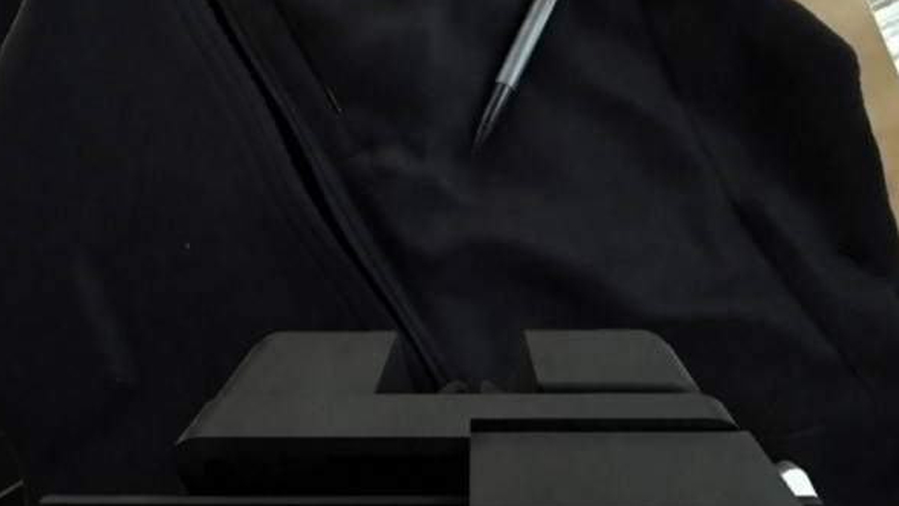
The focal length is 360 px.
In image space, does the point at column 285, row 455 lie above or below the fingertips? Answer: Below.
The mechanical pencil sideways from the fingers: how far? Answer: Right 2.8 cm.
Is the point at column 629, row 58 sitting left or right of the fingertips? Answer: Right.
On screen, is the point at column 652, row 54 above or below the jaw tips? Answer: Above.
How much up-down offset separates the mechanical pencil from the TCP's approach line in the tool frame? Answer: Up 14.3 cm.
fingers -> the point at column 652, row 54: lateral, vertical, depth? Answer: Right 8.4 cm, up 12.8 cm, forward 8.1 cm.
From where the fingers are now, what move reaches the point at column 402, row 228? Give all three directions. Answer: Left 3.1 cm, up 5.8 cm, forward 3.7 cm.
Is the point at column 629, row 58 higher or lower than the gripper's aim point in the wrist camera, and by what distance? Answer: Up 12.6 cm.
